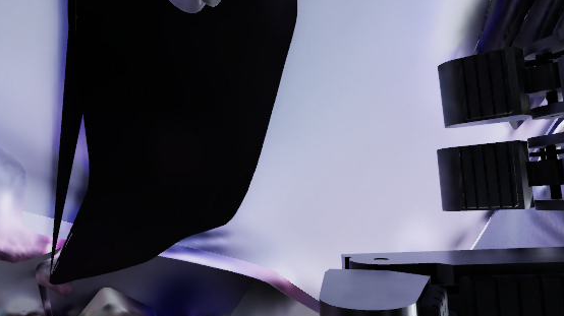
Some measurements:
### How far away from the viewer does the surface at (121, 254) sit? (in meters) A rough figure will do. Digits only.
0.21

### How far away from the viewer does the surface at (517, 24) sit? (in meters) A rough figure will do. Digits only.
0.32

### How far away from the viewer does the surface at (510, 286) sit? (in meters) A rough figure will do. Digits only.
0.06

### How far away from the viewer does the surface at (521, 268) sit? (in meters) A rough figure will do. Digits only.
0.07

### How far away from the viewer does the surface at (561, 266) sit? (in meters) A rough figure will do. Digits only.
0.07

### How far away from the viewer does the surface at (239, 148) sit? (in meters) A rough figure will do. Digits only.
0.23

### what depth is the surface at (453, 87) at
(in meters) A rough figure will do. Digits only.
0.13

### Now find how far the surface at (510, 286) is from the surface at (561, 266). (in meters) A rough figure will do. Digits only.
0.01

